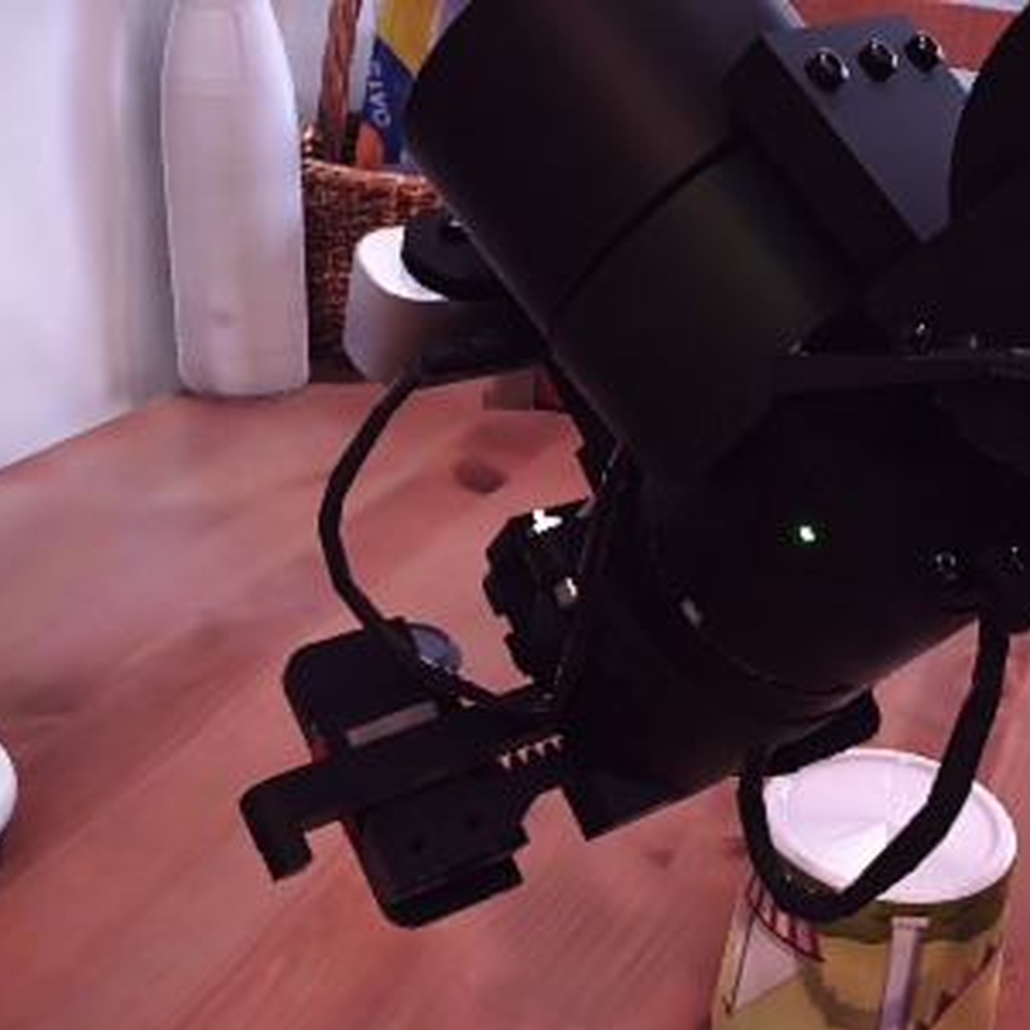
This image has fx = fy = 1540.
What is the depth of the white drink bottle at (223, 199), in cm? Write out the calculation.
Physical span ≈ 6.7 cm
Opposite edges: (168, 202), (300, 196)
Span in pixels = sqrt((300 - 168)^2 + (202 - 196)^2) = 132 px
Distance = focal length * physical span / span in pixels = 1540 * 6.7 / 132 = 78.2 cm
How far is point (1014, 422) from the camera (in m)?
0.194
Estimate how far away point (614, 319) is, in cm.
22.2
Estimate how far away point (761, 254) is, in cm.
21.3
